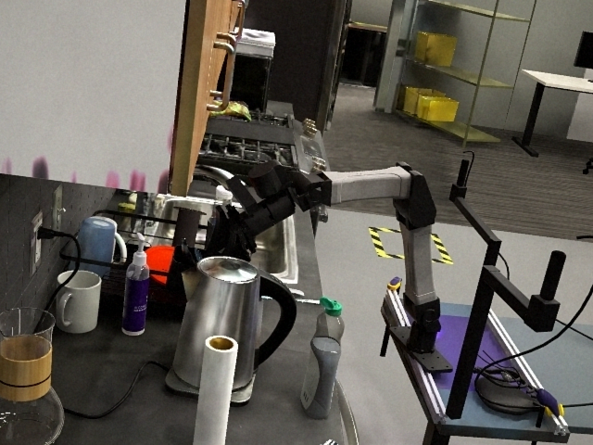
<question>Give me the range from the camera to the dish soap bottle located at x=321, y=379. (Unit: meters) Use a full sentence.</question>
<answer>The dish soap bottle located at x=321, y=379 is at a depth of 1.40 metres.</answer>
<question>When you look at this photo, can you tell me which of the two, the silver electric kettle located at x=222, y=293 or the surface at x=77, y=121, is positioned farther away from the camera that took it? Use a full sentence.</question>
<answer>Seen from the camera, of the silver electric kettle located at x=222, y=293 and the surface at x=77, y=121 the further one is the silver electric kettle located at x=222, y=293.</answer>
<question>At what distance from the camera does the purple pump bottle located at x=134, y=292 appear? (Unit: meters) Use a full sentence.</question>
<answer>The range from the camera to the purple pump bottle located at x=134, y=292 is 1.58 metres.</answer>
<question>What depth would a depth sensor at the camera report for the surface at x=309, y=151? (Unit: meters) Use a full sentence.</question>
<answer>The distance between the lens and the surface at x=309, y=151 is 2.94 metres.</answer>
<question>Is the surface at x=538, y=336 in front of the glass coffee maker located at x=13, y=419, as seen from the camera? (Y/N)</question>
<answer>N</answer>
